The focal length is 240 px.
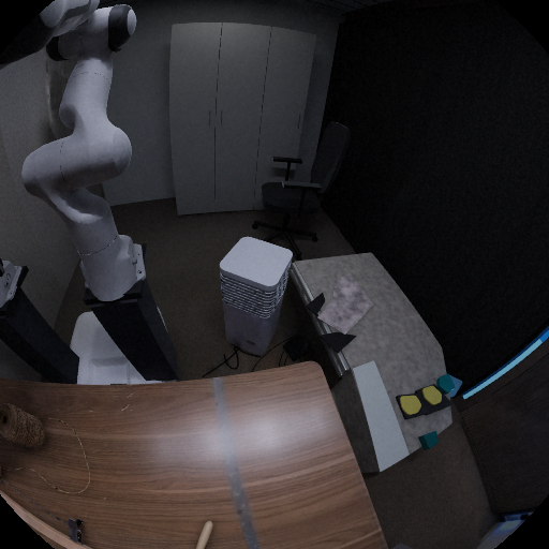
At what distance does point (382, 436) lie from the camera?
817mm

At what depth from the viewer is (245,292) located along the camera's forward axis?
102.8 centimetres

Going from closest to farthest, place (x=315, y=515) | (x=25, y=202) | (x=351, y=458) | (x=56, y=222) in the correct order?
(x=315, y=515) → (x=351, y=458) → (x=25, y=202) → (x=56, y=222)

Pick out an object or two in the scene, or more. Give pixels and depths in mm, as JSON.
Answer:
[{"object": "air purifier", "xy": [250, 301], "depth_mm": 1063}, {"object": "power brick", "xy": [293, 344], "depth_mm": 1423}, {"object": "papers", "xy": [339, 317], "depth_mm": 1278}]

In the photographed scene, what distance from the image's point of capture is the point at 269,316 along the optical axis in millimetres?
1110

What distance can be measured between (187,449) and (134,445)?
0.100 meters

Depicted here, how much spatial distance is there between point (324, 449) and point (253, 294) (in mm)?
732

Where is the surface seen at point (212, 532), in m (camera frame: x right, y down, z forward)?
(-0.098, 0.412, 0.219)

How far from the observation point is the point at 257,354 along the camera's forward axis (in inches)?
53.96

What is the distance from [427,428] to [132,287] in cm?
133.3

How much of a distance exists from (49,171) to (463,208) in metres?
1.652

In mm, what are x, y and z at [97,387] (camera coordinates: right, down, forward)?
(-362, 231, 364)

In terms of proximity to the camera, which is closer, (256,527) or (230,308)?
(256,527)

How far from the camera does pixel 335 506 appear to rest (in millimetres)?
268

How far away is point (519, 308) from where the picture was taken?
2.425 feet

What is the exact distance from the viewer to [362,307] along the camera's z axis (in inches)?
53.26

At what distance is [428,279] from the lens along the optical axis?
1.369 metres

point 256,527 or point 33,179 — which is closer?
point 256,527
